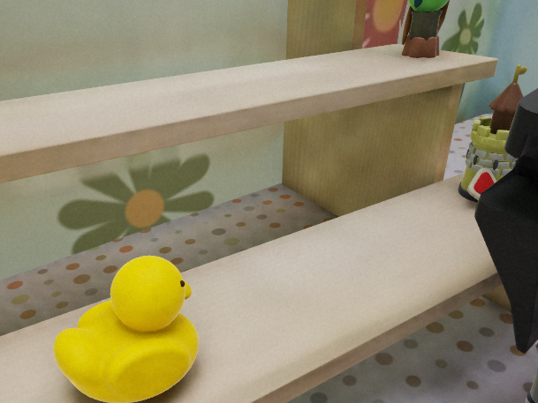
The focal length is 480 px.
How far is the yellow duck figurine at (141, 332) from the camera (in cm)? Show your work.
Real span ≈ 3.8 cm
Edges: (84, 394), (188, 283)
Span in the image = √((188 − 84)² + (394 − 283)²) = 152 px
Distance from the camera = focal length × real span ÷ span in the image = 480 × 3.8 ÷ 152 = 12.0 cm
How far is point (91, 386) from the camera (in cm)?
11.7
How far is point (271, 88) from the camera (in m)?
0.20
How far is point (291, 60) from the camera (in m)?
0.25
